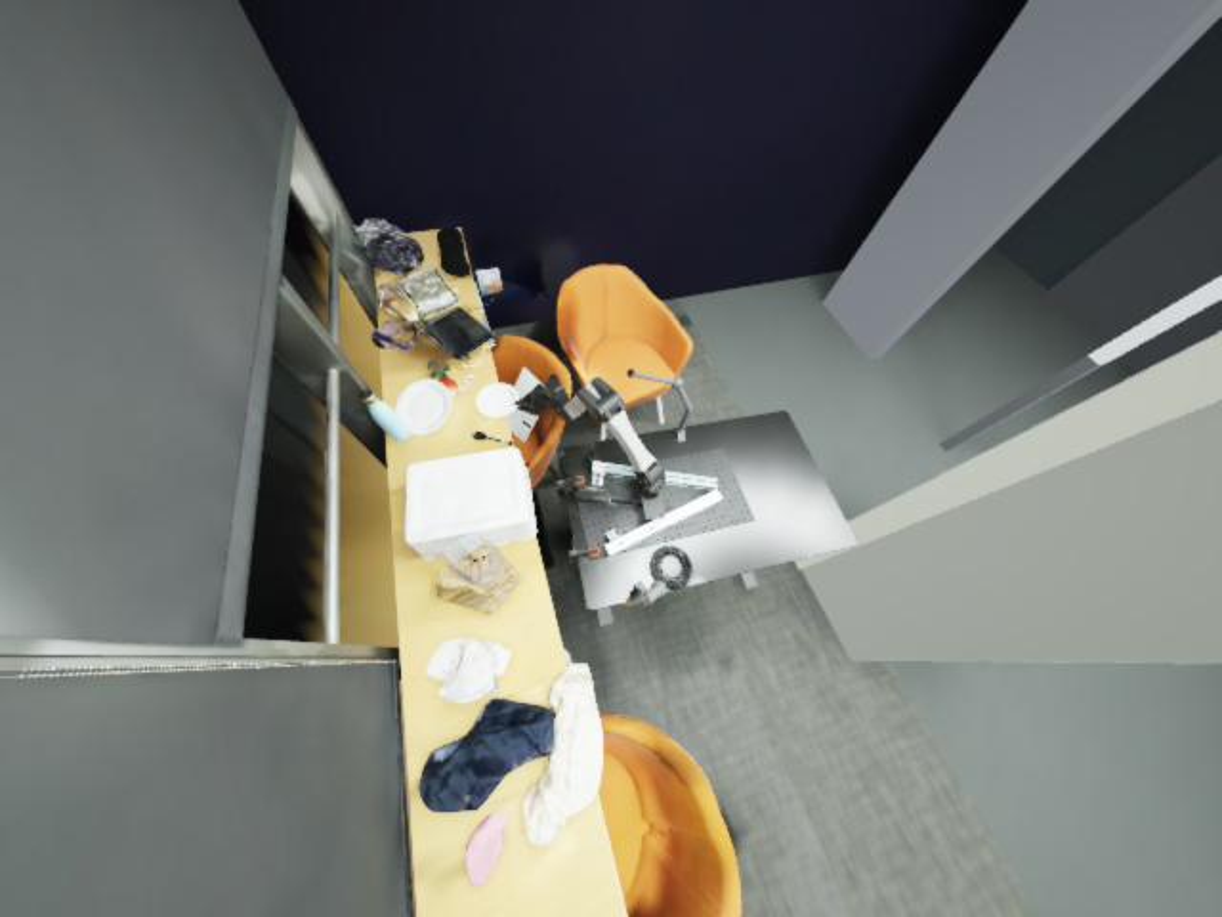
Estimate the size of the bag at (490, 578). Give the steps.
Actual size ≈ 23.8 cm
Opposite edges: (444, 563), (517, 587)
Size in the image = sqrt((517 - 444)^2 + (587 - 563)^2) = 77 px
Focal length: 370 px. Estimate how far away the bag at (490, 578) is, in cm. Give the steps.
Depth = focal length * actual size / size in the image = 370 * 23.8 / 77 = 114.4 cm
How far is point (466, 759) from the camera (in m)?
0.959
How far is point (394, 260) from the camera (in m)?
1.766
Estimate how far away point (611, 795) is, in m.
1.197
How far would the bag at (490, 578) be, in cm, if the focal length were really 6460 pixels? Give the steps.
Depth = focal length * actual size / size in the image = 6460 * 23.8 / 77 = 1996.7 cm
